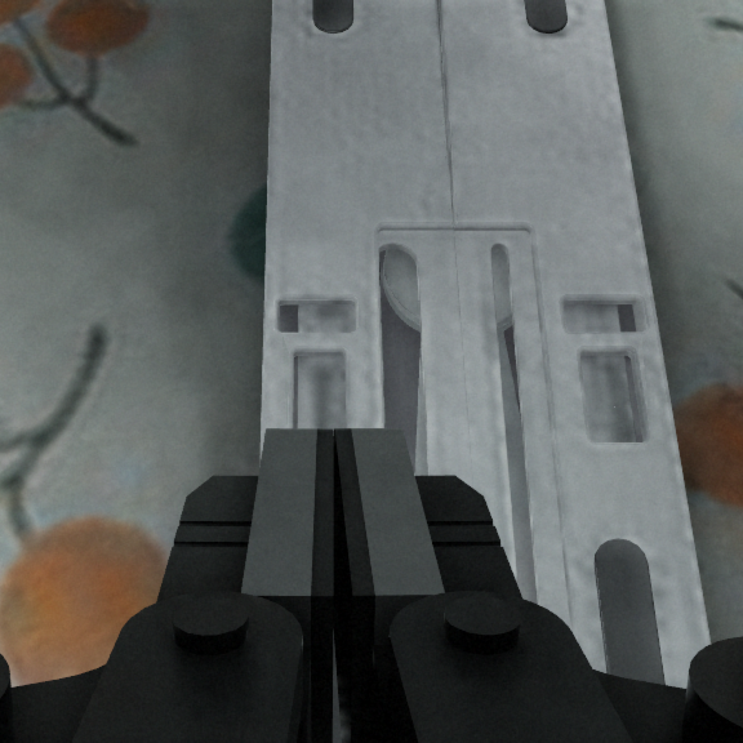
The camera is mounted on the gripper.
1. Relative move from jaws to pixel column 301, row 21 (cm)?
left: 0.4 centimeters, up: 4.6 centimeters, forward: 11.8 centimeters
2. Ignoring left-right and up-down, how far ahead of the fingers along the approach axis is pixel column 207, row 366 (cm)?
9.1 centimeters
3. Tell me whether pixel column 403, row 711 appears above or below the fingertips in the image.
below
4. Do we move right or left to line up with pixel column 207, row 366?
left
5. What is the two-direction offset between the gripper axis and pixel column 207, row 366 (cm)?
left: 2.0 centimeters, down: 1.1 centimeters
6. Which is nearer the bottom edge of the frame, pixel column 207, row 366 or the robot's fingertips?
the robot's fingertips
